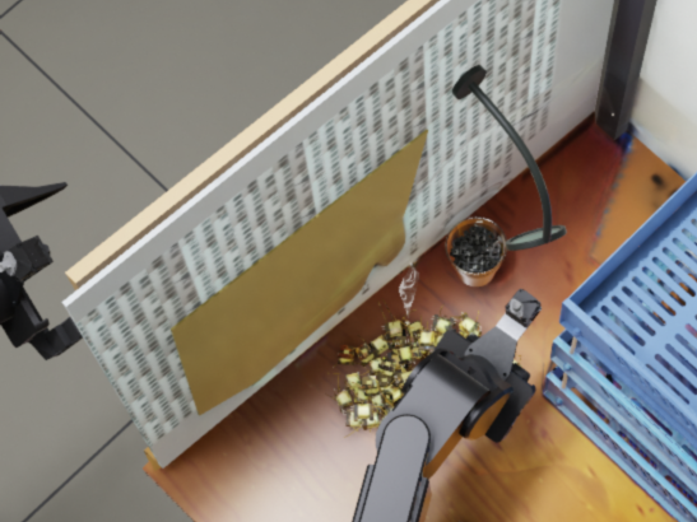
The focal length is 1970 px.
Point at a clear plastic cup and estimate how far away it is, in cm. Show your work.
Location: (477, 282)
Edges: (460, 220), (494, 274)
Apparent span = √((494 - 460)² + (274 - 220)²) = 64 px
Actual span ≈ 6.5 cm
Depth = focal length · actual span / apparent span = 1970 · 6.5 / 64 = 200.1 cm
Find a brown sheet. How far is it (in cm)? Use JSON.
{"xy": [244, 311], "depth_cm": 176.4}
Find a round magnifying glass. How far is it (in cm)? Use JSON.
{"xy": [543, 233], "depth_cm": 180.0}
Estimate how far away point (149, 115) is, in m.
2.895
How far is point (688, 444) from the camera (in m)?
1.863
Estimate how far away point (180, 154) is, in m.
2.875
